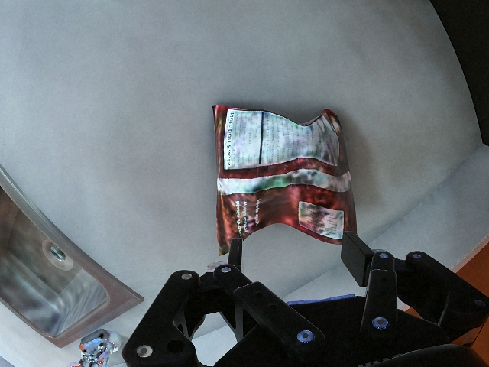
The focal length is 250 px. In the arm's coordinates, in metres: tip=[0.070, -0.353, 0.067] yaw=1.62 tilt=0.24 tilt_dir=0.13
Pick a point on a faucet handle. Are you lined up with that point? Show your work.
Faucet handle: at (102, 357)
Spot straight below the gripper: (283, 210)
Offset right in the picture ≈ -0.292 m
Offset up in the picture ≈ -0.289 m
Picture right, in the arm's axes = (cos(yaw), sin(yaw)) = (cos(1.62), sin(1.62)) = (-0.049, 0.999)
Picture up, in the arm's axes = (-sin(yaw), cos(yaw)) = (-0.999, -0.049)
Move = offset right × picture right + offset up × picture up = -0.292 × (-0.049, 0.999) + (-0.289) × (-0.999, -0.049) = (0.303, -0.278) m
New position = tip + move = (0.070, -0.353) + (0.303, -0.278) = (0.373, -0.631) m
Distance to move = √(0.303² + (-0.278)²) = 0.411 m
Lined up (within 0.02 m)? 0.411 ≥ 0.02, so no
